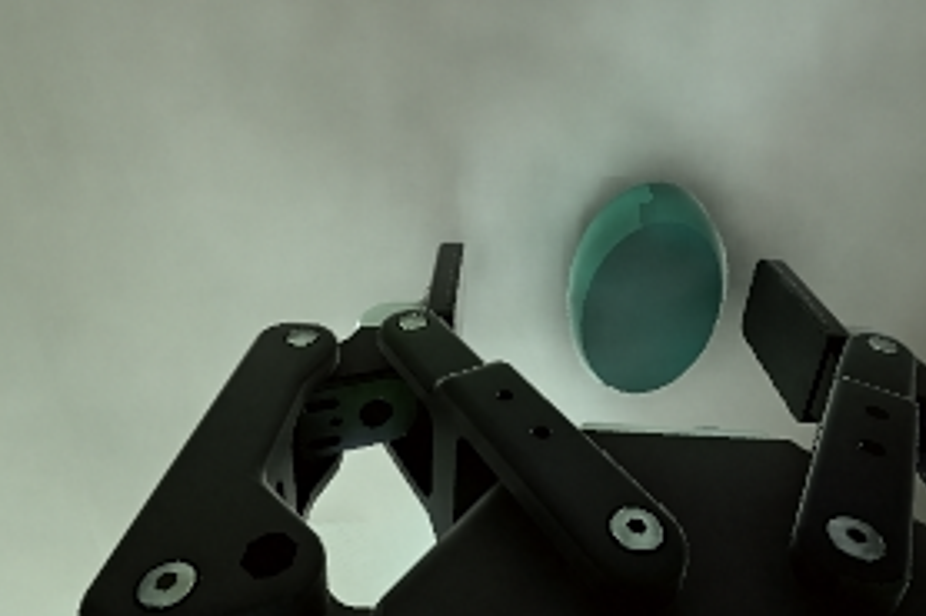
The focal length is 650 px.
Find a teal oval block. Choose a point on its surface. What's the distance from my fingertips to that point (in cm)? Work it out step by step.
Where the fingertips would meet: pixel (603, 271), depth ≈ 17.3 cm
Teal oval block: pixel (664, 261), depth ≈ 16.1 cm
Forward = object depth − fingertip depth = 16.1 − 17.3 = -1.2 cm
Right of the fingertips ≈ 1.4 cm
Down from the fingertips ≈ -0.3 cm
Straight-line distance = √(forward² + right² + down²) = √((-1.2)² + 1.4² + (-0.3)²) = 1.9 cm
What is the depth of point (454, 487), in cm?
9.9
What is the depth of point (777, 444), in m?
0.098
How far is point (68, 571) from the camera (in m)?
0.245
